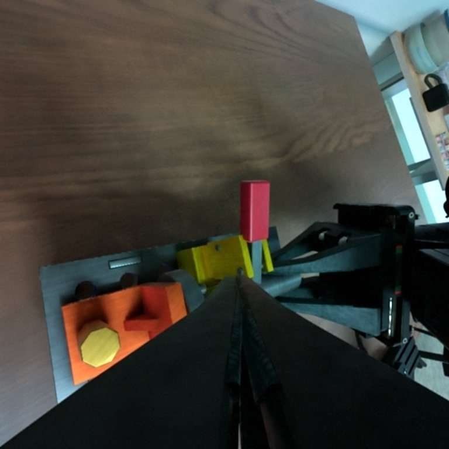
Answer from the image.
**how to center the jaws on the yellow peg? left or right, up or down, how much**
Left 59 mm; down 35 mm

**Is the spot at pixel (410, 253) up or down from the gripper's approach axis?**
Down

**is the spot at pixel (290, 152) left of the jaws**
No

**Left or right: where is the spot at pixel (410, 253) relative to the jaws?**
Right

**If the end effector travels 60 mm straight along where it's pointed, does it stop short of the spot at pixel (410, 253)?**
Yes

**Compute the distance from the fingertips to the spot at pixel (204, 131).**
280 mm

